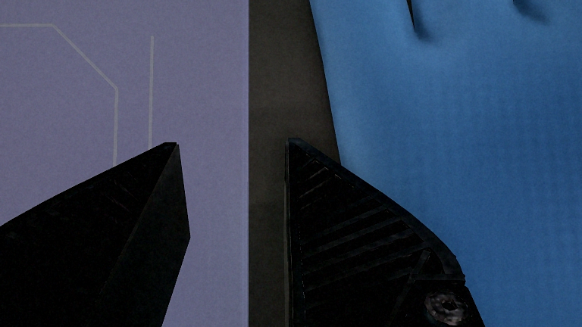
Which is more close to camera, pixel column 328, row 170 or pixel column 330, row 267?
pixel column 330, row 267
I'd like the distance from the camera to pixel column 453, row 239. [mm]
about 112 mm
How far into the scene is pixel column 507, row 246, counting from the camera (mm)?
about 112 mm
